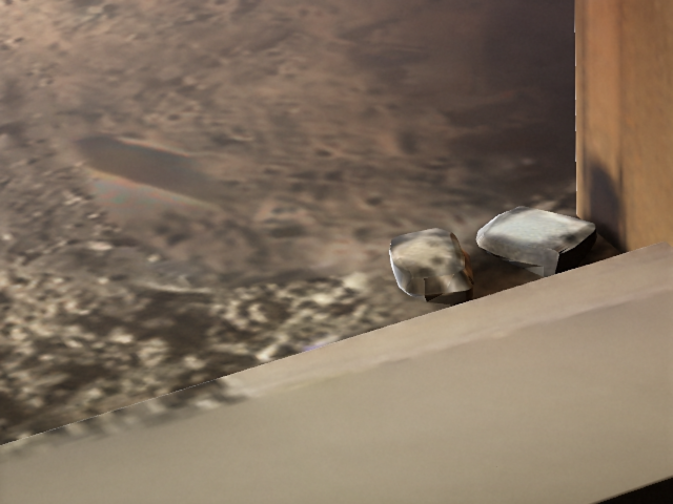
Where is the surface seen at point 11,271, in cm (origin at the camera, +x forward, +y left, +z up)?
(81.5, 10.0, -0.6)

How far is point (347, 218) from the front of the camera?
2.708ft

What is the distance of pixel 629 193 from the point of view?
0.772 metres

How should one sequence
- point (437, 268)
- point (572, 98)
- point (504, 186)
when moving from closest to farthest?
point (437, 268) → point (504, 186) → point (572, 98)

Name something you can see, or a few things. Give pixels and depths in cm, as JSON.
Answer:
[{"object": "loose stone", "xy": [537, 237], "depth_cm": 77.9}]

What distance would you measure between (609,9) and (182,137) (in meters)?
0.193

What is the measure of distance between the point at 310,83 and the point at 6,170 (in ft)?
0.373

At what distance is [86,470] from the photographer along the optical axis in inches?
26.31

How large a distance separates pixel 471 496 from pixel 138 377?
0.137 meters

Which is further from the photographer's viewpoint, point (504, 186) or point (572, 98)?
point (572, 98)

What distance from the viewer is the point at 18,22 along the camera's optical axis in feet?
3.329

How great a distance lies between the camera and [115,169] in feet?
2.887

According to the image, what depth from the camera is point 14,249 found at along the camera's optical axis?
0.830 meters

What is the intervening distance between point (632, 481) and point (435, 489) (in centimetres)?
4.8

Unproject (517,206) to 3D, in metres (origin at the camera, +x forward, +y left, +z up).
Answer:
(0.821, -0.056, 0.014)

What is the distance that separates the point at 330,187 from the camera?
848 millimetres

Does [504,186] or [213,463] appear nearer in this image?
[213,463]

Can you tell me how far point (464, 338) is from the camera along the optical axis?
2.339 feet
